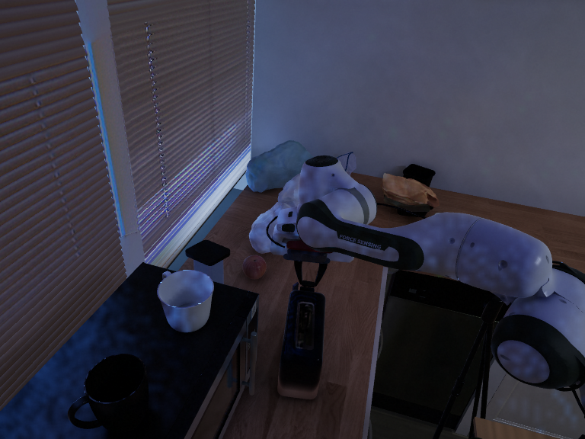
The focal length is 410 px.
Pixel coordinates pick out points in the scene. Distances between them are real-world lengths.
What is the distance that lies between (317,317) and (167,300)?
0.354 metres

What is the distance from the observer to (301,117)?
1938mm

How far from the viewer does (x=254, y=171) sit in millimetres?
1753

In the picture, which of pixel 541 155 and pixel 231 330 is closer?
pixel 231 330

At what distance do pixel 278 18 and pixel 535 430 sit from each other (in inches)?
81.42

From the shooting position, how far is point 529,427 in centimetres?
178.3

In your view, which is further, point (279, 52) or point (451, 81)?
point (279, 52)

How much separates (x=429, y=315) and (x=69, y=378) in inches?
50.53

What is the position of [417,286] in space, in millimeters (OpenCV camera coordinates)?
(468, 252, 1546)

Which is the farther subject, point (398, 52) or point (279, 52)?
point (279, 52)

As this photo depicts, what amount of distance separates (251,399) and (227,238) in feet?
2.116

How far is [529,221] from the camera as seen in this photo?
5.773 ft

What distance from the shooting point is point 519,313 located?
59.6 cm

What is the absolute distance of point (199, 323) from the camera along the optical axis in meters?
0.803

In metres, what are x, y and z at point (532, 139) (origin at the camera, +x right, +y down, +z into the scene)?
(0.997, -0.331, 1.722)

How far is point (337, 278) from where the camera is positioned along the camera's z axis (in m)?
1.363

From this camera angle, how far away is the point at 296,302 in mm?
1016
